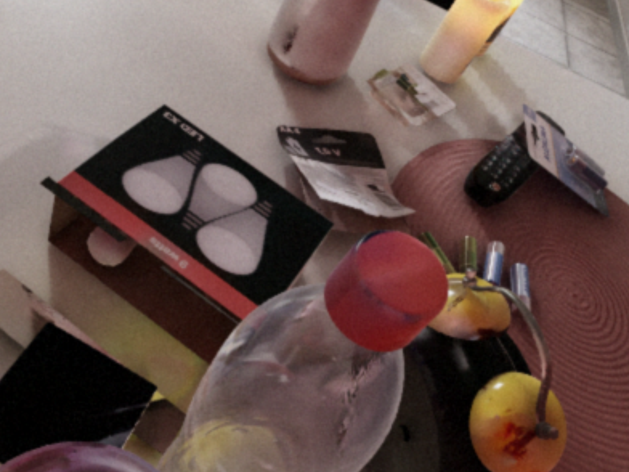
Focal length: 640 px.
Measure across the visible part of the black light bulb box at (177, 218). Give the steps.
Actual size ≈ 12.4 cm
Edge pixels: (119, 295), (230, 150)
Size in pixels = √((230 - 119)² + (295 - 150)²) = 183 px
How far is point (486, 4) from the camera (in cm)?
66.2
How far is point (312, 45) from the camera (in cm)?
61.0
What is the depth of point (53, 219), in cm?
41.8
